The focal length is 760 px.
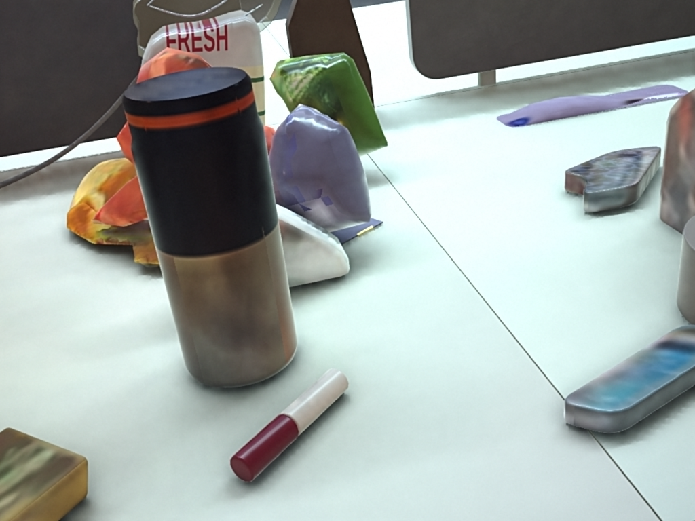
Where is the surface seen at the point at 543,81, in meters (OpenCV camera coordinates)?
(0.248, -0.227, 0.967)

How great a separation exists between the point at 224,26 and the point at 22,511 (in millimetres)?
531

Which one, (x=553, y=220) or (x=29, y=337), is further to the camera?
(x=553, y=220)

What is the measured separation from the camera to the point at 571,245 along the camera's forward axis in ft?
1.877

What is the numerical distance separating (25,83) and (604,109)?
0.640 metres

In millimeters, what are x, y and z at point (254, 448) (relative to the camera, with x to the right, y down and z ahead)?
(-47, 95, 386)

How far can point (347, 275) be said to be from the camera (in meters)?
0.569

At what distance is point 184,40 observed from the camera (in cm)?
74.7

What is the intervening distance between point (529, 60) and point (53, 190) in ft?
1.957

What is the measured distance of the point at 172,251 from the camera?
0.418 metres

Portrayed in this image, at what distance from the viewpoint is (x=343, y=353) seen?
18.88 inches

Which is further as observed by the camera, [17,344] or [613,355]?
[17,344]

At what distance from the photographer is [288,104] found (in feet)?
2.399

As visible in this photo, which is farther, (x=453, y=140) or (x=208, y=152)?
(x=453, y=140)

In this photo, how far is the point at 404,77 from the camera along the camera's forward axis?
1060 mm

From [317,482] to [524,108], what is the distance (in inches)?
23.05

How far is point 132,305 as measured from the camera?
1.855 ft
